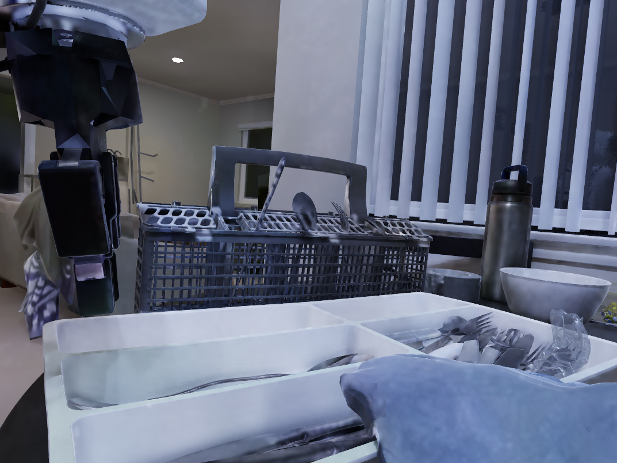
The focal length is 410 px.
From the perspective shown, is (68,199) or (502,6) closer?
(68,199)

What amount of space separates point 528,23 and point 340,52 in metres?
0.570

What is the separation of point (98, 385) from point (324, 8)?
144.7cm

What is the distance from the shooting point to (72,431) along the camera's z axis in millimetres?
209

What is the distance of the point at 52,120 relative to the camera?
0.241 metres

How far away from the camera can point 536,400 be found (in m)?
0.229

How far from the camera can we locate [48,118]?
241 mm

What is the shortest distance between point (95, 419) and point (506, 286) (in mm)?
652

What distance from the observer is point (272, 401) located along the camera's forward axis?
0.280 meters

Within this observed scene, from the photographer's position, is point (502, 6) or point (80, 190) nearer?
point (80, 190)

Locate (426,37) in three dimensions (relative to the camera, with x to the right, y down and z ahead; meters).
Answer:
(0.379, -0.622, 1.339)

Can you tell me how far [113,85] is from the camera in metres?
0.258

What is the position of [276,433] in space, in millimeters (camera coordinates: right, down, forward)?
(-21, 135, 274)

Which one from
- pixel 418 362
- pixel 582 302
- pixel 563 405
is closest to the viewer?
pixel 563 405

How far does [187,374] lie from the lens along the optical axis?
338 mm

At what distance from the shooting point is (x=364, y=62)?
1.337 m

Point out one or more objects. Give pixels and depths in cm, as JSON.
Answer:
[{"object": "grey dishwasher cutlery basket", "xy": [220, 212], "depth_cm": 58.1}, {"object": "dark metal water bottle", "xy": [502, 248], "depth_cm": 82.0}, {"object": "metal spoon", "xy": [304, 213], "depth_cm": 56.8}]

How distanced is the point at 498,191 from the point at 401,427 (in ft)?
2.390
